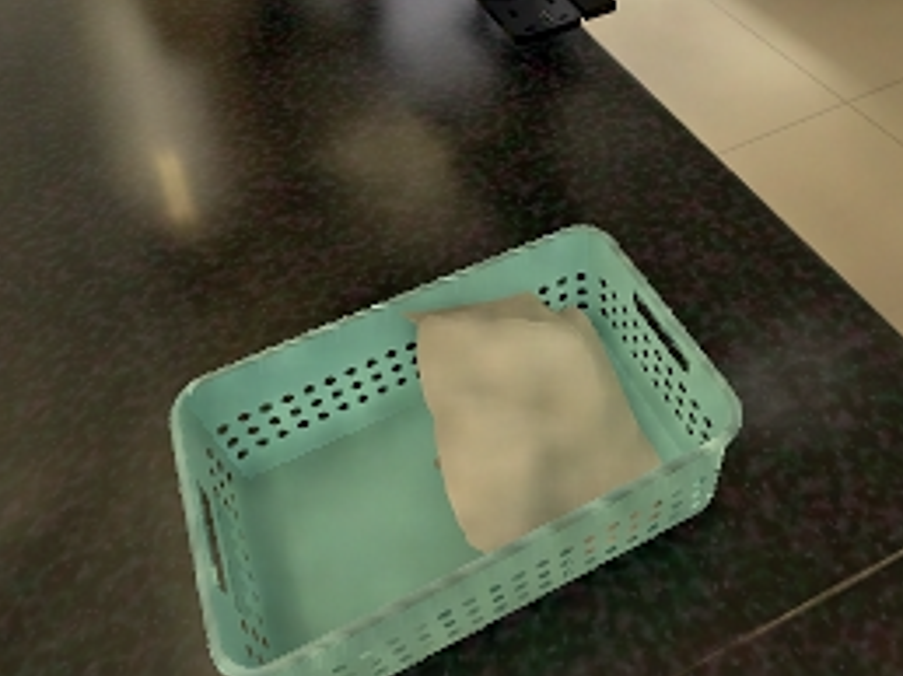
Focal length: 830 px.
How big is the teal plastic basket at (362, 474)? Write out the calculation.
Actual size ≈ 26.8 cm
Opposite edges: (196, 576), (685, 332)
Size in the image = √((685 - 196)² + (576 - 332)²) = 546 px
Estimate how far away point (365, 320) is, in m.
0.475
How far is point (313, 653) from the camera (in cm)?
34.4
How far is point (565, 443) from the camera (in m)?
0.474
